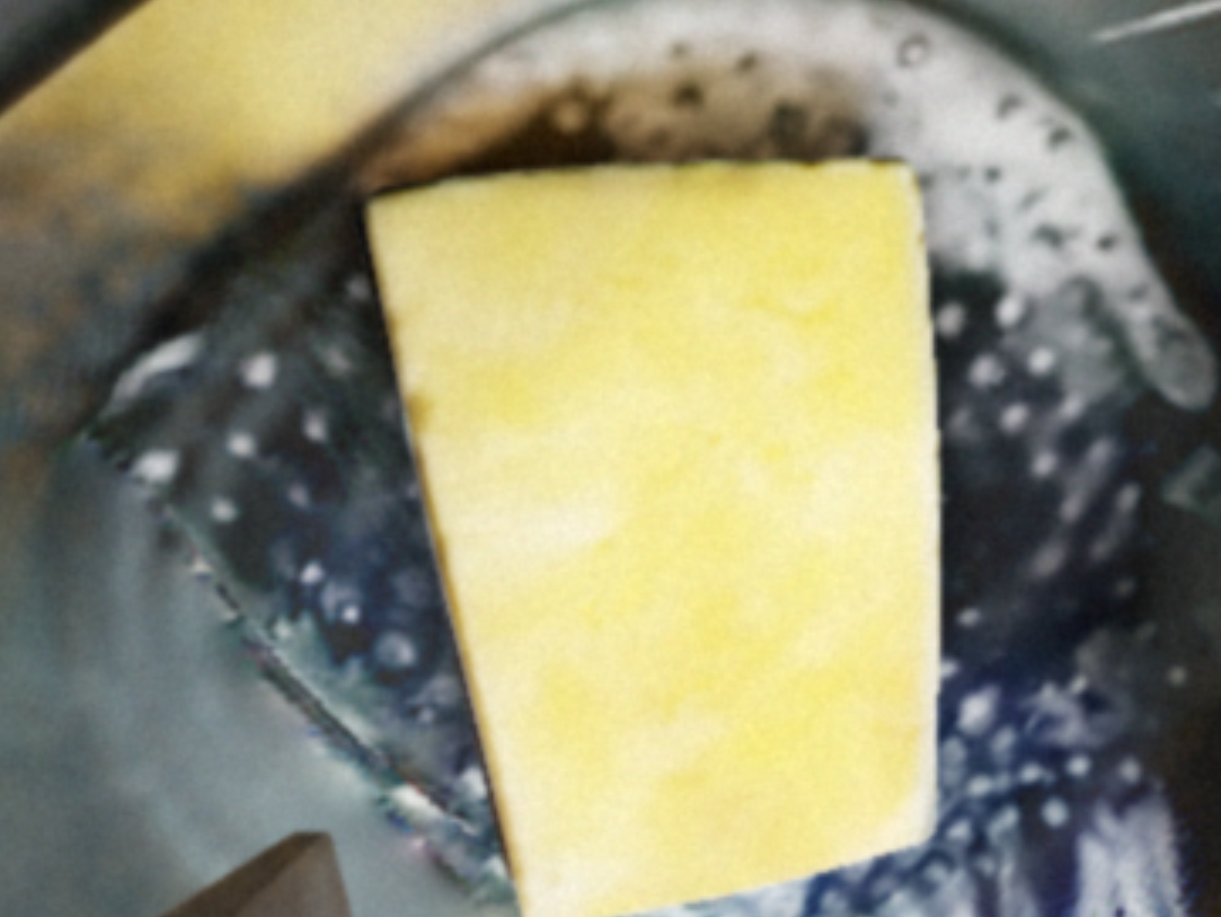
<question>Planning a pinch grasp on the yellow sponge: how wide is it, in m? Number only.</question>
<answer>0.076</answer>
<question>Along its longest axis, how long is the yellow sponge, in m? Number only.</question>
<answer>0.112</answer>
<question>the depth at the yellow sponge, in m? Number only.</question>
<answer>0.157</answer>
